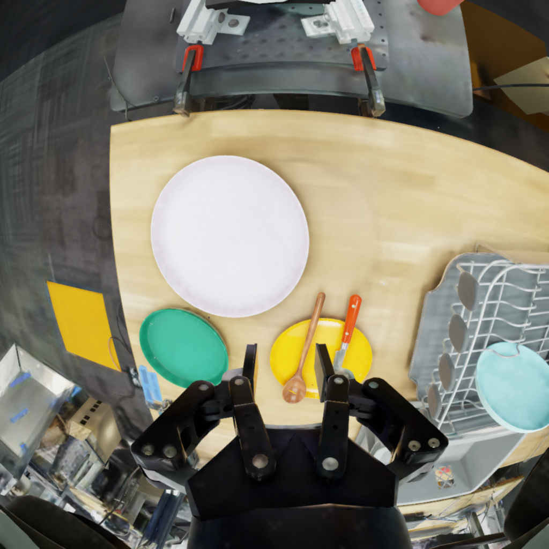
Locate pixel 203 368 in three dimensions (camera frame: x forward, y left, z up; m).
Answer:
(0.492, 0.139, -0.182)

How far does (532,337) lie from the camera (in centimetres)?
34.4

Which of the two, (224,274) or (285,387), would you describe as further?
(285,387)

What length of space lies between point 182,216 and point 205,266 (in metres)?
0.09

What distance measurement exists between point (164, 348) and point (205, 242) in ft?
0.79

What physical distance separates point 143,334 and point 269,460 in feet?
1.54

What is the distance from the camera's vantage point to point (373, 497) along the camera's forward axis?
0.224ft

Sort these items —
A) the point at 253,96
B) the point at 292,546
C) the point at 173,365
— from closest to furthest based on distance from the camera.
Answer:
the point at 292,546 → the point at 253,96 → the point at 173,365

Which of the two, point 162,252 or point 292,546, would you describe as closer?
point 292,546

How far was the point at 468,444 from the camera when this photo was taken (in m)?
0.50

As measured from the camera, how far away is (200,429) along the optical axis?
12.5 cm

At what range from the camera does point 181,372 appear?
0.51m

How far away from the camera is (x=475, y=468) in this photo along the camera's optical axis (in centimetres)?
44.7

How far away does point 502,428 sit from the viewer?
35.1 centimetres

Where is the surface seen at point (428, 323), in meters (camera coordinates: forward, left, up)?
(0.379, -0.246, -0.078)

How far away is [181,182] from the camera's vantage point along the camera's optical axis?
37.4 centimetres

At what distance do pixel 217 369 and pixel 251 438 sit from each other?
1.388 feet
